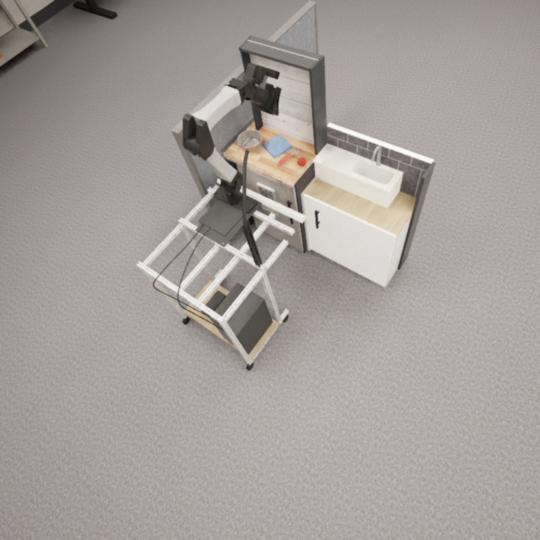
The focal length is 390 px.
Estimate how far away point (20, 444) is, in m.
1.90
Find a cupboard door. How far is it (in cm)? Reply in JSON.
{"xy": [372, 241], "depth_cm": 173.1}
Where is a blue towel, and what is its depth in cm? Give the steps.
Position in the image: (272, 144)
Endpoints: (267, 151), (287, 139)
Span in the image = sqrt((287 - 267)^2 + (151 - 139)^2) = 23 px
True span ≈ 10.7 cm
Depth = focal length * true span / span in the image = 390 * 10.7 / 23 = 181.4 cm
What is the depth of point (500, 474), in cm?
154.8
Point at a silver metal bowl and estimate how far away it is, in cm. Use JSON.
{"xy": [255, 142], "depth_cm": 183.3}
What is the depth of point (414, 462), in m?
1.61
